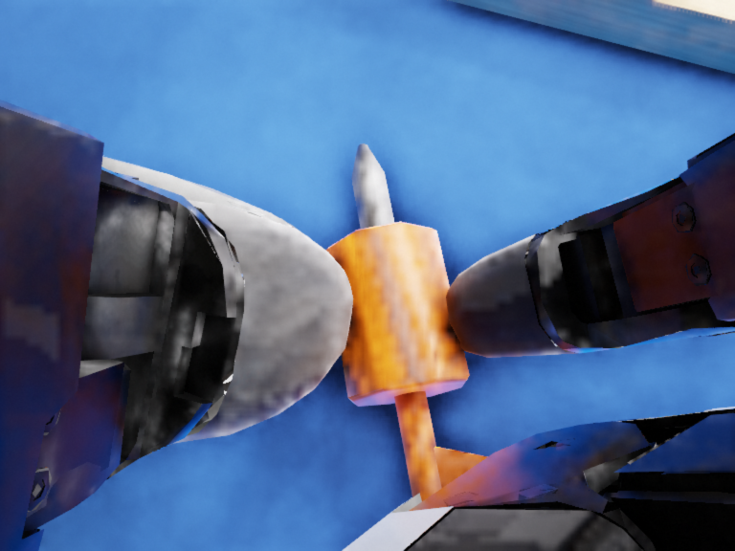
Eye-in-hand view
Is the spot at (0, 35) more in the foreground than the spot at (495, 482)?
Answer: No
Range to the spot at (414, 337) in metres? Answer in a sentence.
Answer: The camera is separated from the spot at (414, 337) by 0.088 meters.
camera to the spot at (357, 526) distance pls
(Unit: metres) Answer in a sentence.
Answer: The distance from the camera to the spot at (357, 526) is 0.100 meters.
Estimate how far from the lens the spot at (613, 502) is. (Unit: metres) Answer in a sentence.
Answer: The spot at (613, 502) has a depth from the camera of 0.040 meters.
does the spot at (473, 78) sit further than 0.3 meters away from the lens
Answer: No
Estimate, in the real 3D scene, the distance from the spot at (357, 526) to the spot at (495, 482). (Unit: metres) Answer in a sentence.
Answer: Between the spot at (357, 526) and the spot at (495, 482), the distance is 0.062 meters.
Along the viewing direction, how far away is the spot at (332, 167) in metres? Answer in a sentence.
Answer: The scene depth at the spot at (332, 167) is 0.121 meters.
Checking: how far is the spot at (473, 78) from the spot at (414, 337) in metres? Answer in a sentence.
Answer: The estimated distance from the spot at (414, 337) to the spot at (473, 78) is 0.064 meters.
